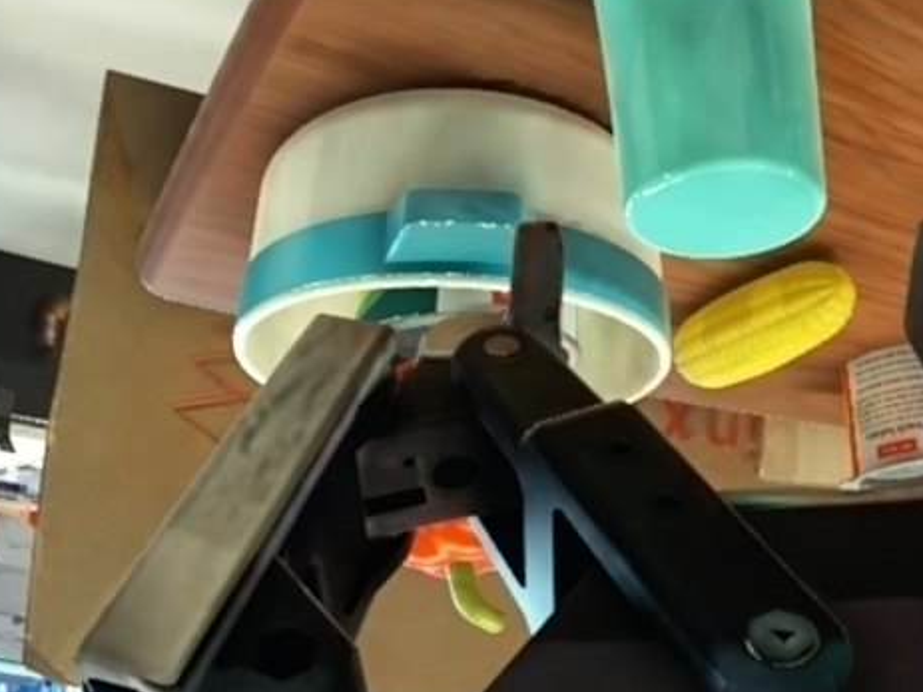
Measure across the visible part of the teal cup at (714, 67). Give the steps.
Physical size ≈ 4.1 cm
Endpoints: (606, 76), (815, 60)
Apparent size = √((815 − 606)² + (76 − 60)²) = 210 px
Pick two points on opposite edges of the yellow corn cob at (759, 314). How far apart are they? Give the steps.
Physical size ≈ 3.2 cm
Endpoints: (745, 285), (783, 362)
Apparent size = √((783 − 745)² + (362 − 285)²) = 86 px
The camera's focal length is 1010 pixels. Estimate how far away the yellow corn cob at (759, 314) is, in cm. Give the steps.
Distance = focal length × physical size ÷ apparent size = 1010 × 3.2 ÷ 86 = 37.6 cm
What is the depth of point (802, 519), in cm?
9.5
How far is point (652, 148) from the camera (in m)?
0.182
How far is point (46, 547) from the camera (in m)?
0.376
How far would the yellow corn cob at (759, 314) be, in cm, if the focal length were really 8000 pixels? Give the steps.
Distance = focal length × physical size ÷ apparent size = 8000 × 3.2 ÷ 86 = 297.7 cm
